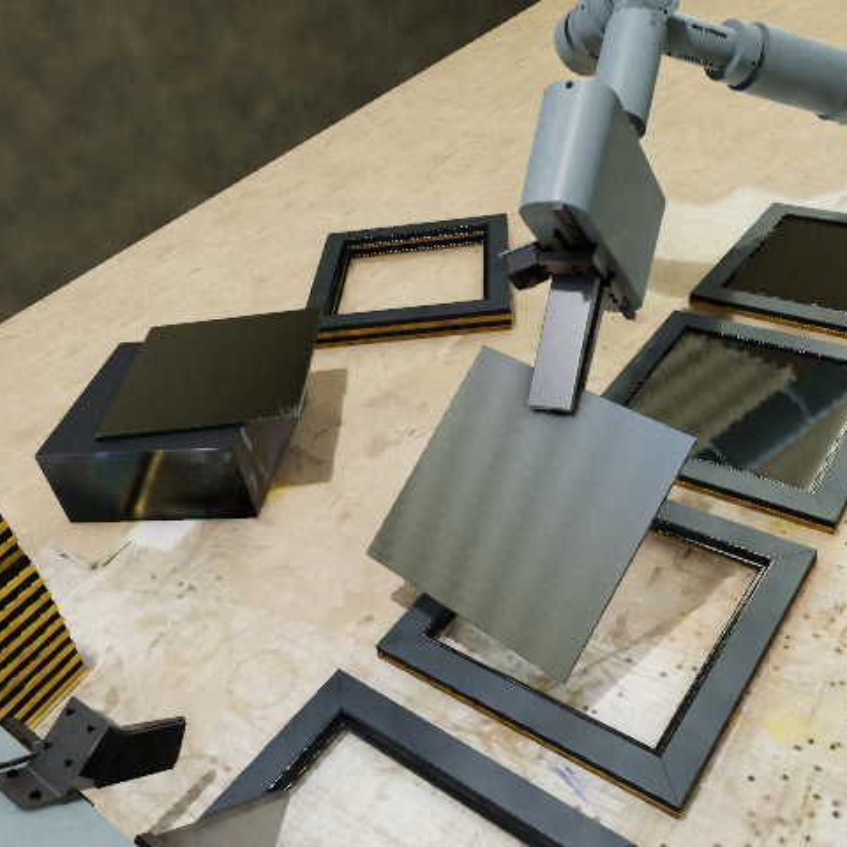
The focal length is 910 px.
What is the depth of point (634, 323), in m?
0.857
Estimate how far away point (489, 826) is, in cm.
49.0
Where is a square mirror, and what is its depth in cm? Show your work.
Location: (579, 479)
Endpoints: (465, 619), (589, 391)
Apparent size = √((589 - 465)² + (619 - 391)²) = 260 px
Physical size ≈ 15.9 cm
Distance from the camera = focal length × physical size / apparent size = 910 × 15.9 / 260 = 55.6 cm
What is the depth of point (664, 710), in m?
0.531
